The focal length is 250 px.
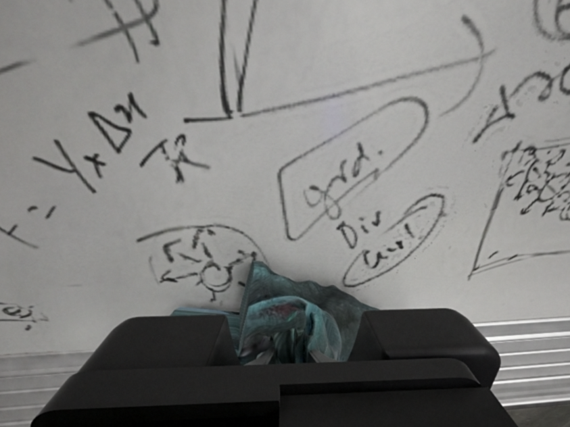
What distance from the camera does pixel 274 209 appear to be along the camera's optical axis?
18.2 cm

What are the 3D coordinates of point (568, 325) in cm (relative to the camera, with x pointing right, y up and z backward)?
(32.0, -12.6, -25.9)

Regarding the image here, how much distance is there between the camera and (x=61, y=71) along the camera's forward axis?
0.458 feet

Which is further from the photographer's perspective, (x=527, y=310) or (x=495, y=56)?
(x=527, y=310)

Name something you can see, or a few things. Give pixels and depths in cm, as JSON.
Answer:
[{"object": "black marker drawing", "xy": [531, 151], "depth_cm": 16.6}]

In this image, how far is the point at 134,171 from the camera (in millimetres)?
167

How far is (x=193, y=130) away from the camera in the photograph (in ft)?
0.51

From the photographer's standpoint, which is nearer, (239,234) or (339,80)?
(339,80)

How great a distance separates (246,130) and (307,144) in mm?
40

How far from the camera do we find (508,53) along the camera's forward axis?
13.8 cm

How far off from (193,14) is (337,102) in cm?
8.7

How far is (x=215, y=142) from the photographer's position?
6.25 inches

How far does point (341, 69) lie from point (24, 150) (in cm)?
19.5

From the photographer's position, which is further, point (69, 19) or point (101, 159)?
point (101, 159)

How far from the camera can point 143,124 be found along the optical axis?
153mm

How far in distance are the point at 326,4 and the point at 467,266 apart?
230 mm

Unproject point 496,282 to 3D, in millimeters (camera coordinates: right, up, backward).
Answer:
(205, -67, -227)

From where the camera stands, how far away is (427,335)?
0.132ft
